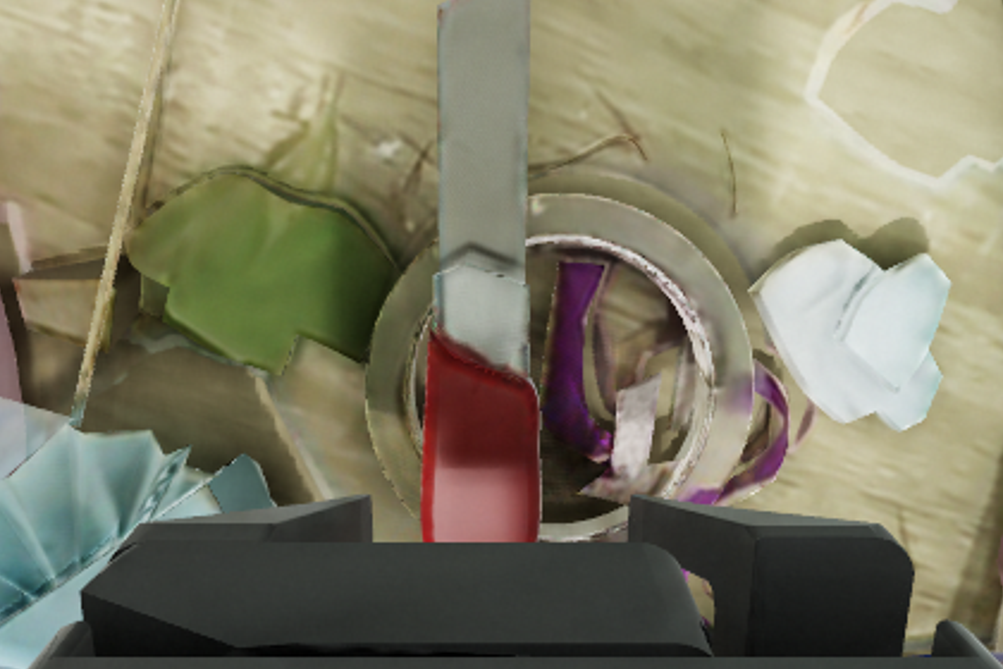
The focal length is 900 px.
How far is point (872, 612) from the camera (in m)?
0.12
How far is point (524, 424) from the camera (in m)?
0.20
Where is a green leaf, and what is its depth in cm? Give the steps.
Location: (220, 261)
Edges: (227, 357), (283, 194)
Span in the image = sqrt((283 - 227)^2 + (357 - 194)^2) = 172 px
Real span: about 4.3 cm
Depth = focal length * real span / span in the image = 900 * 4.3 / 172 = 22.5 cm
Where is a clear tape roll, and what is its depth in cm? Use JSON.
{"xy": [717, 438], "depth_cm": 22.6}
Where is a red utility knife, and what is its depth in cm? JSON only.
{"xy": [488, 459], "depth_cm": 20.2}
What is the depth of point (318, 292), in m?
0.23
